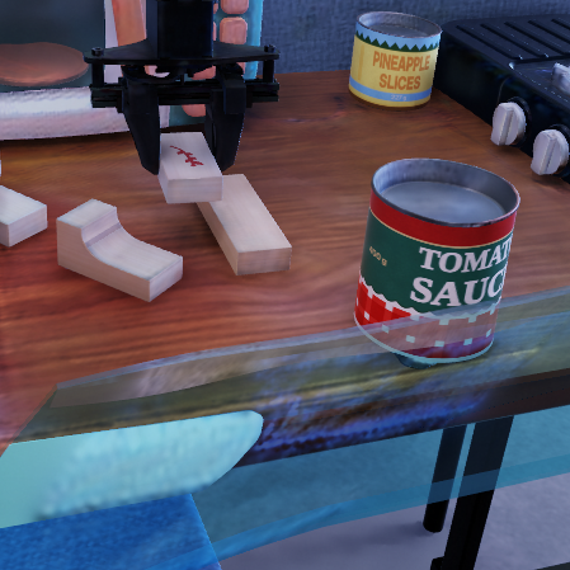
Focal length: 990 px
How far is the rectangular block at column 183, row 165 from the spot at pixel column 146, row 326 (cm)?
9.3 cm
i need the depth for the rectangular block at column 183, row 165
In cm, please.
52.3 cm
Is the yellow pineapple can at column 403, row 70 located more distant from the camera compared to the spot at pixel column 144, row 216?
yes
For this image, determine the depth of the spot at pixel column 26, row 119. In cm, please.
63.0 cm
